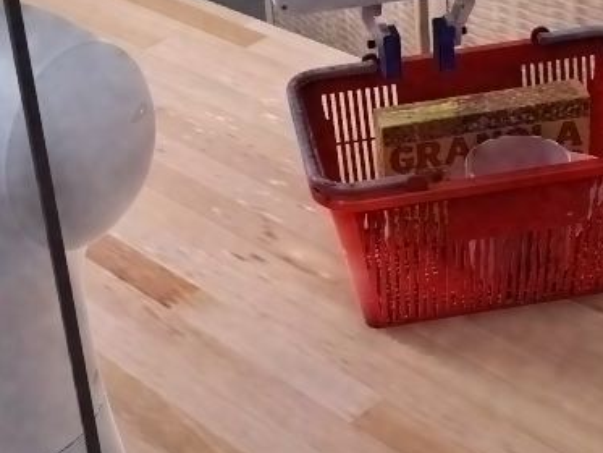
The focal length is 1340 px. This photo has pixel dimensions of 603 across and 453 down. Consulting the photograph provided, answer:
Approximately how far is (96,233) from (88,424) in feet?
0.273

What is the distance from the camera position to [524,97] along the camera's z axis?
3.366 ft

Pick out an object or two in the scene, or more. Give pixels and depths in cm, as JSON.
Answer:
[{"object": "red shopping basket", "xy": [480, 73], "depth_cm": 107.3}]

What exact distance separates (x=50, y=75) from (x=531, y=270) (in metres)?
0.530

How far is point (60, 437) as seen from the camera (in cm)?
70.0

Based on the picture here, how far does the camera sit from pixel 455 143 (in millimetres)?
1029

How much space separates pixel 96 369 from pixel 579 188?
38.5cm

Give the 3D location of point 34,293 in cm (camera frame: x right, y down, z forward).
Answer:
(-12.5, 3.1, 62.9)

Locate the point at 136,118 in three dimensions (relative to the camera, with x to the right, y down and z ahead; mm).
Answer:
(-71, -46, 572)

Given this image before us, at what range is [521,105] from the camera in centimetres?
101.8

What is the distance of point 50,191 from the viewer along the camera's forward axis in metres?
0.506

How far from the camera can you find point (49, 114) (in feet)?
1.777

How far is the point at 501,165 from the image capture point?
40.99 inches

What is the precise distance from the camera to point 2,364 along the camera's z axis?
2.151ft

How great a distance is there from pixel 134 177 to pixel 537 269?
19.57 inches
